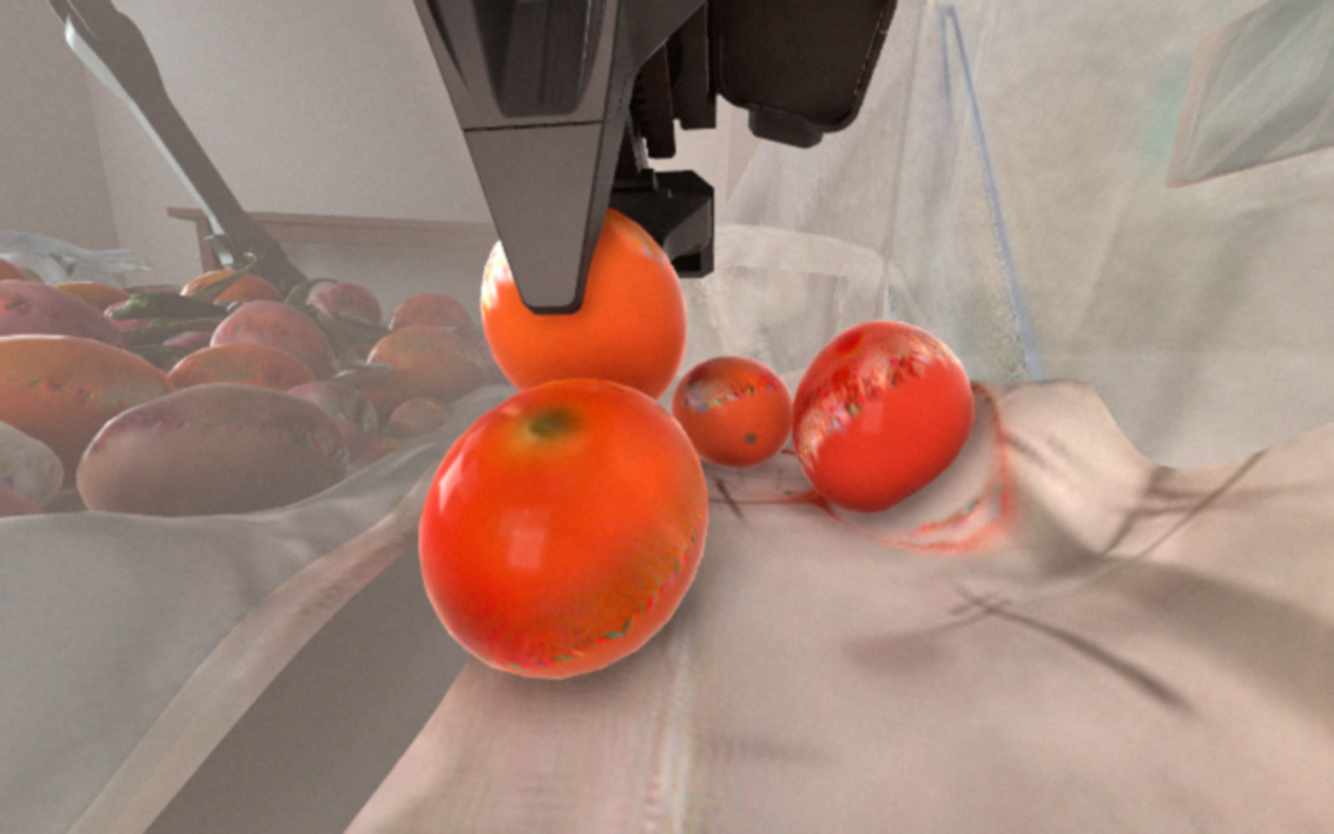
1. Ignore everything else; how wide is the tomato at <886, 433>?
Approximately 5.3 centimetres.
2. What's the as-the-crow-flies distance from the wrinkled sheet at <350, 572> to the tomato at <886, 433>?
Approximately 12.0 centimetres.
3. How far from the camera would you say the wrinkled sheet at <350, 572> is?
Approximately 6.9 centimetres.
